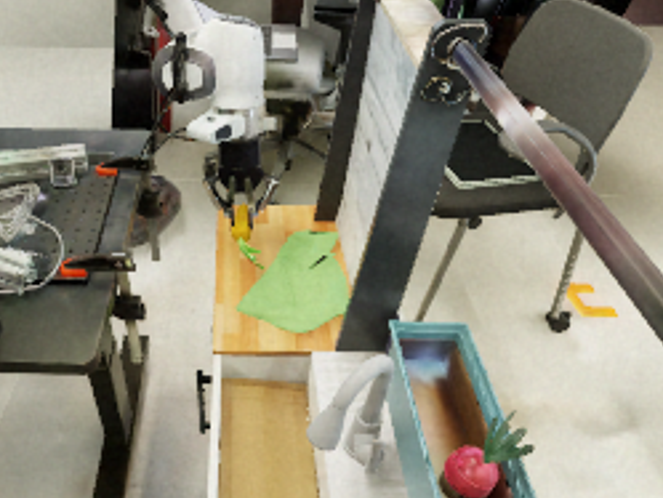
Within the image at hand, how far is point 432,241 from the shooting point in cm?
209.3

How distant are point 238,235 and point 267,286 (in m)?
0.106

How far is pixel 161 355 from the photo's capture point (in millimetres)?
1520

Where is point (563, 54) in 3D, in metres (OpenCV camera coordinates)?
(0.556, -0.490, 1.585)

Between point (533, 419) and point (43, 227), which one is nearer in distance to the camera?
point (43, 227)

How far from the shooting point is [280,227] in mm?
1124

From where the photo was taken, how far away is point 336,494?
0.722 metres

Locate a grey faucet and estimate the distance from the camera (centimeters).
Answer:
[323, 427], 61.6 centimeters

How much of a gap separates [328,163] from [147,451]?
2.745 ft

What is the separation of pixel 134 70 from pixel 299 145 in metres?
0.709

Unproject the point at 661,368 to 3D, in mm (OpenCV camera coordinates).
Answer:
(891, 347, 1773)

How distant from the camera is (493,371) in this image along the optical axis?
1670 millimetres

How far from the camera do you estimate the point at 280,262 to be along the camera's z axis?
40.82 inches

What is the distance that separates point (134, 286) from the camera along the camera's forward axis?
1.711 meters

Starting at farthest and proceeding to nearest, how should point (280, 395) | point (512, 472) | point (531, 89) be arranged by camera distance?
point (531, 89), point (280, 395), point (512, 472)

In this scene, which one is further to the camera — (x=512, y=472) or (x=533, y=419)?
(x=533, y=419)

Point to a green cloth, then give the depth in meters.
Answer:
(312, 278), 1.007 meters

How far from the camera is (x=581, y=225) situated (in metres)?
0.378

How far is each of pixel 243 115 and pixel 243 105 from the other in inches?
0.65
